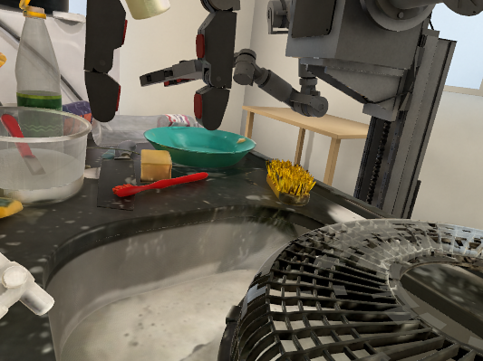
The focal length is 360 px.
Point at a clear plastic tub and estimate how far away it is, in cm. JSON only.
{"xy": [53, 134], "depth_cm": 56.9}
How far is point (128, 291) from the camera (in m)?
0.449
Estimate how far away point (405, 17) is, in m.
0.661
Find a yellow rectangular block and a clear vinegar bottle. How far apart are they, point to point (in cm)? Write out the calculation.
Yellow rectangular block: at (159, 162), depth ≈ 55.0 cm
Clear vinegar bottle: at (46, 79), depth ≈ 56.2 cm
Gap across the image ≈ 22.6 cm
Depth gap = 56.2 − 55.0 = 1.2 cm
Straight-line distance = √(gap across the image² + depth gap²) = √(22.6² + 1.2²) = 22.6 cm
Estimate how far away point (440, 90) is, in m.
0.921
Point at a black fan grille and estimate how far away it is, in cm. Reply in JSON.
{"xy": [341, 248], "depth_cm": 29.8}
